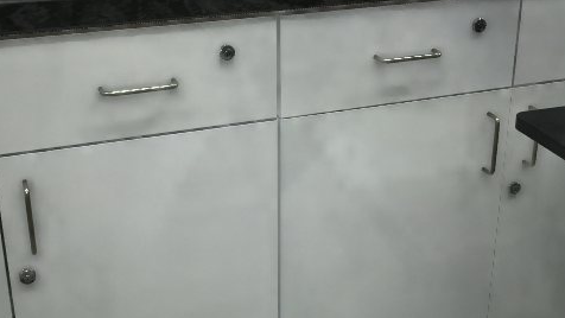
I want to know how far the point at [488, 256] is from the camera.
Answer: 1.48 meters
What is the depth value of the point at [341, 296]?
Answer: 1.39 meters
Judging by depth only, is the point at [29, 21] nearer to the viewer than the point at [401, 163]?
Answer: Yes
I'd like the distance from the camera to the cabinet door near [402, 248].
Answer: 1.40 meters
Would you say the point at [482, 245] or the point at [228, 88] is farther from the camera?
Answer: The point at [482, 245]
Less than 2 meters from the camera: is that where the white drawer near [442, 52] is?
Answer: Yes
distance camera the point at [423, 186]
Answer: 1.37 meters
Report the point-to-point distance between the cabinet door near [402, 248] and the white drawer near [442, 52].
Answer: 0.35 meters
